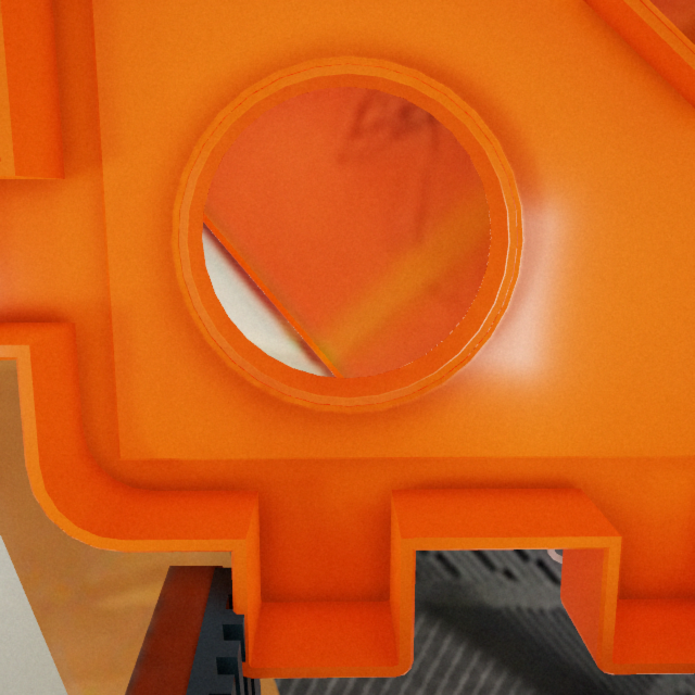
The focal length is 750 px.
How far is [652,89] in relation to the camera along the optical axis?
76 millimetres

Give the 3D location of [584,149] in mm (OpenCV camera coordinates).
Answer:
(24, -20, 77)

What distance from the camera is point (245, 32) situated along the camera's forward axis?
0.244 feet

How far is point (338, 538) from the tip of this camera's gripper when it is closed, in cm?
2.1

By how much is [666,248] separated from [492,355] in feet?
0.070

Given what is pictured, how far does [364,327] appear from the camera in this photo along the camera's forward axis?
0.523ft

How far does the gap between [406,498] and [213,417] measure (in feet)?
0.076

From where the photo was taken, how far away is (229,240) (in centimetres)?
15.6

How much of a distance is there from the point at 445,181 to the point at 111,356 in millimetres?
92

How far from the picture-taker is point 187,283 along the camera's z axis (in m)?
0.072

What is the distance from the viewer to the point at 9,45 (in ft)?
0.213

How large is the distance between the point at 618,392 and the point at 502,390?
0.013 m

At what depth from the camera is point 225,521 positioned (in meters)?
0.077

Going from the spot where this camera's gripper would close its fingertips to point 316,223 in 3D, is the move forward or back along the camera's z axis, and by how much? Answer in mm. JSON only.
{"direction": "forward", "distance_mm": 69}

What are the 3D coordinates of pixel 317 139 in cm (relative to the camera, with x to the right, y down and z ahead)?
(-0.6, -4.2, 15.2)

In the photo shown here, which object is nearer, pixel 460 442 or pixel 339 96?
pixel 460 442

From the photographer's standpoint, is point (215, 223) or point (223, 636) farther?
point (215, 223)

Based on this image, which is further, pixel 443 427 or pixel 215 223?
pixel 215 223

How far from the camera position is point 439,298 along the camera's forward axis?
6.24 inches

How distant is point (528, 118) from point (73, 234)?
0.160ft

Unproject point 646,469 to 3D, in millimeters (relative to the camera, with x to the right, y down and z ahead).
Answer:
(34, 14, 86)

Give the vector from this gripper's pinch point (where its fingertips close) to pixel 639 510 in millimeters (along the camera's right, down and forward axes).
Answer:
(18, -16, 1)

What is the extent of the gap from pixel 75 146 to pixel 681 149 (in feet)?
0.205

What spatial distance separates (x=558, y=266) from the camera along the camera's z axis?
0.079m

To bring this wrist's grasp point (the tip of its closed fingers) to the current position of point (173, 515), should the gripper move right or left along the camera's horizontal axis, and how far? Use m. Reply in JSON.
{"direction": "left", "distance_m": 0.034}
